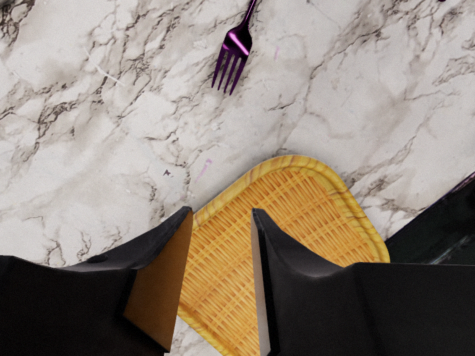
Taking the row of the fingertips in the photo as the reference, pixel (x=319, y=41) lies above it.
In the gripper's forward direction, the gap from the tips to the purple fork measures 15 cm.
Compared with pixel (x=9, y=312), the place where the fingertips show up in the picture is higher.
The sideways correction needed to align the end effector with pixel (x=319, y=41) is 8 cm to the right.
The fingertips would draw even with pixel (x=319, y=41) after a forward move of 16 cm.
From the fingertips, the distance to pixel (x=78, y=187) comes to 16 cm.
